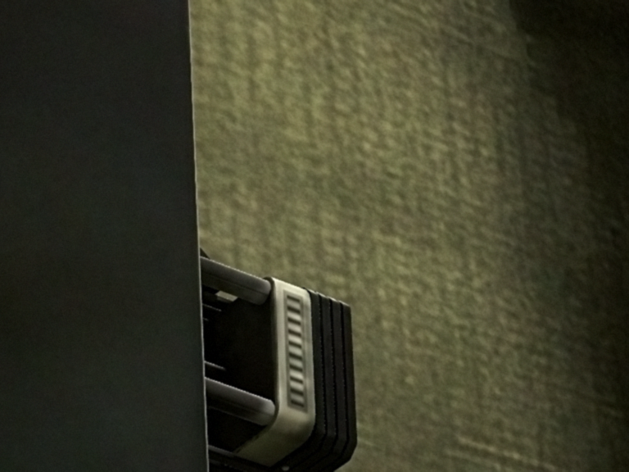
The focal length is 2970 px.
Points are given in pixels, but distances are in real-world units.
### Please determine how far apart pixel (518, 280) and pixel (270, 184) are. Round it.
0.3 metres

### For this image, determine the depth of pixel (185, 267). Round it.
1.9 metres

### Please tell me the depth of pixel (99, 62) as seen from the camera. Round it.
2.0 metres

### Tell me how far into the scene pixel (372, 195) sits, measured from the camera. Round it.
2.7 metres

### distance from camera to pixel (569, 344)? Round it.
2.8 metres

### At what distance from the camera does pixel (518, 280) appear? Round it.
2.8 metres

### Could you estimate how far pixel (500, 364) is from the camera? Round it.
2.7 metres

